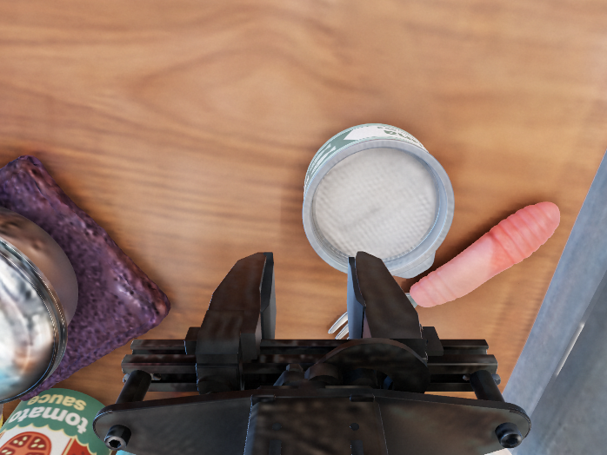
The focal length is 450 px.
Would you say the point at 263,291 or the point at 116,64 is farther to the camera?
the point at 116,64

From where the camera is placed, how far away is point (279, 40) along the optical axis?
0.639 ft

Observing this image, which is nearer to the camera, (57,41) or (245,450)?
(245,450)

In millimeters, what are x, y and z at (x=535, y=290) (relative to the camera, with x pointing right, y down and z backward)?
(128, 35, -247)

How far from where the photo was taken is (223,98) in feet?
0.673

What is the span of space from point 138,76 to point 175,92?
0.054ft

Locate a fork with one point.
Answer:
[457,275]

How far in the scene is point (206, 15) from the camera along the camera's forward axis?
0.191m

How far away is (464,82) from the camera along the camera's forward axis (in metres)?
0.201

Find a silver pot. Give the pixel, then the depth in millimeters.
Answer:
(61, 287), 215 millimeters

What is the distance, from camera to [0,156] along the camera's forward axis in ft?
0.714

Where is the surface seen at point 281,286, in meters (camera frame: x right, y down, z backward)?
(-0.012, 0.033, -0.248)

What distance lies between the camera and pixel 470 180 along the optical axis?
220 mm

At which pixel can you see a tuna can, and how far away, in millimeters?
(388,213), 203 millimeters

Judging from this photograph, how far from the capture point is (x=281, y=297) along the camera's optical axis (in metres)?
0.251

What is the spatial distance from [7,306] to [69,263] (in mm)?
38

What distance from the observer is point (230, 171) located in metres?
0.220

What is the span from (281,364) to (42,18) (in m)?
0.177

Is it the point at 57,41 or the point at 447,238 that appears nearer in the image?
the point at 57,41

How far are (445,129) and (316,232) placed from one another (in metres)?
0.077
